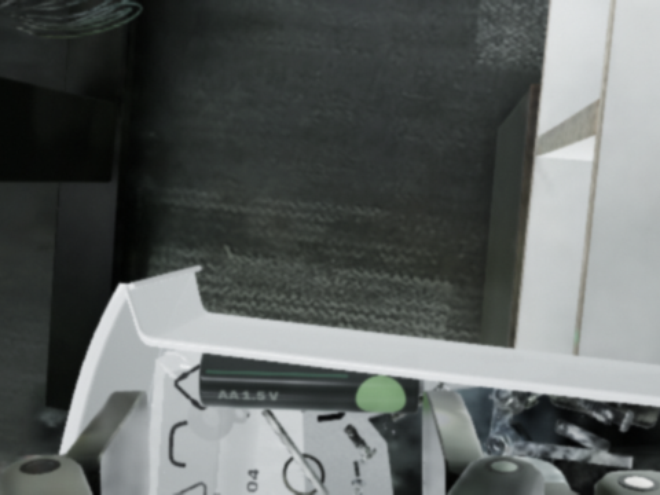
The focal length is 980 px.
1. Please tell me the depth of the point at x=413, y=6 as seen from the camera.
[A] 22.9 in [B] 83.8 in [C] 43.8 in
C
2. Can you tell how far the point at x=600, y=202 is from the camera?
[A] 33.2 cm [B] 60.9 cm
A
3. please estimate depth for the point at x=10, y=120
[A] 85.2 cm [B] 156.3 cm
A
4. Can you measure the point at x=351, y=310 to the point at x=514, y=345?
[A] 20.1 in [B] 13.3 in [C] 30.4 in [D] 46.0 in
A
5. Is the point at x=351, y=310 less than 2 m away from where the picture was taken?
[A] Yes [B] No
A
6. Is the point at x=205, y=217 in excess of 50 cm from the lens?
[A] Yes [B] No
A
